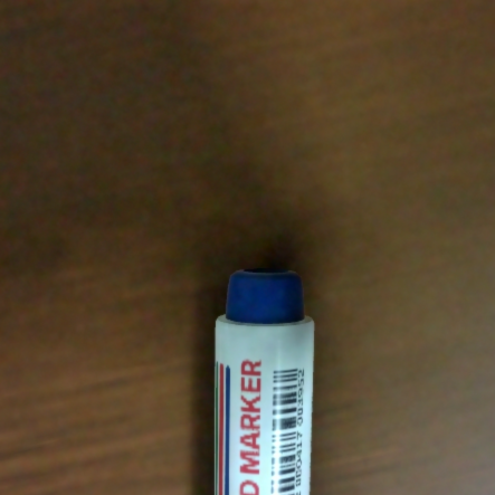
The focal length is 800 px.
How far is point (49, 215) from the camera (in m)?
0.137
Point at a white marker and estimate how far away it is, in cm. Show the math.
Pixel: (279, 390)
Opposite edges: (214, 401), (311, 403)
Span in pixels = √((311 - 214)² + (403 - 401)²) = 97 px
True span ≈ 1.6 cm
Distance = focal length · true span / span in pixels = 800 · 1.6 / 97 = 13.2 cm
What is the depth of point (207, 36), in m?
0.135
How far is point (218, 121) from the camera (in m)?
0.137
